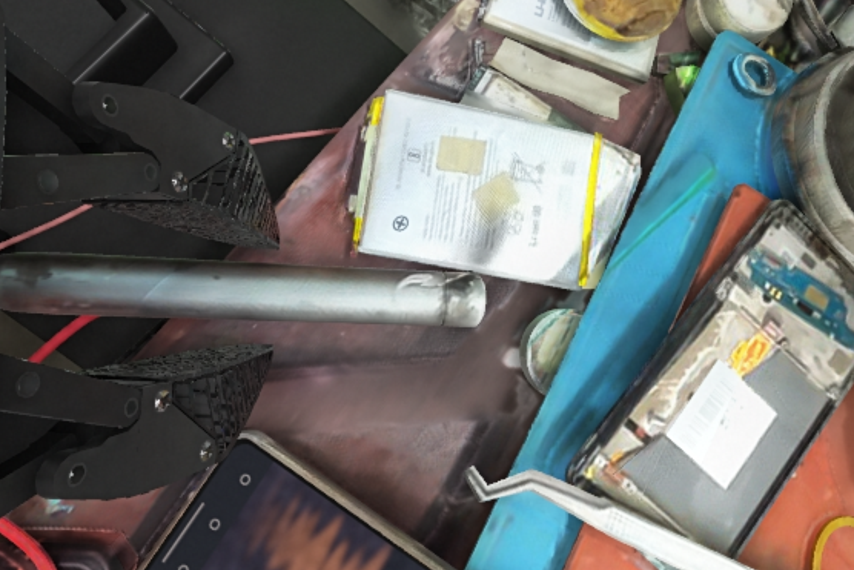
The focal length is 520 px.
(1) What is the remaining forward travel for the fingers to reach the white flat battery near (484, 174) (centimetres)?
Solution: roughly 2.3 centimeters
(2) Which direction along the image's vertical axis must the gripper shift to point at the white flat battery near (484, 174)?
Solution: up
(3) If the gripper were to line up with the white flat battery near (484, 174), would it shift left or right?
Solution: right
